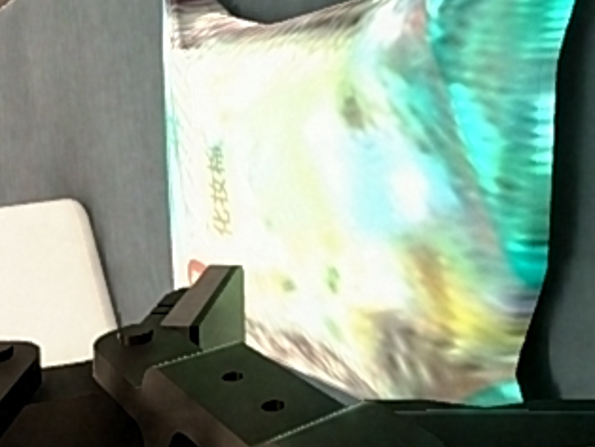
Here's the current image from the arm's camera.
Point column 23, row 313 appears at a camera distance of 18.5 in.
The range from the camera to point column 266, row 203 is 10.0 in.
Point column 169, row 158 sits 13.1 in from the camera.
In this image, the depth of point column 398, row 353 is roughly 8.6 in.
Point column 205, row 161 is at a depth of 11.4 in.
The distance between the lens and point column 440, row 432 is 3.4 in.
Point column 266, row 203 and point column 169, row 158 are 3.7 in apart.
